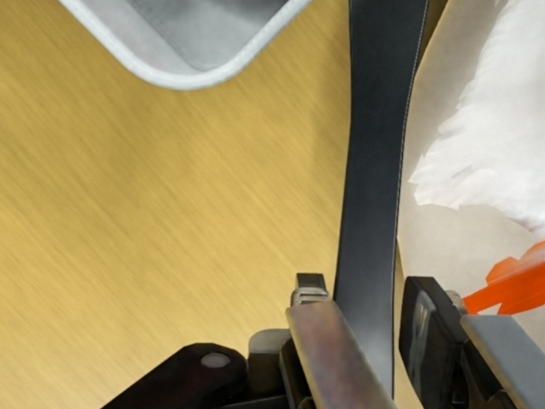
The camera is separated from the point at (515, 154) by twenty-six centimetres.
Measured from the camera, the point at (263, 361) is thirteen centimetres away.
The range from the camera to the point at (76, 281) is thirty-seven centimetres.
The point at (118, 30) lies at roughly twenty-one centimetres from the camera.
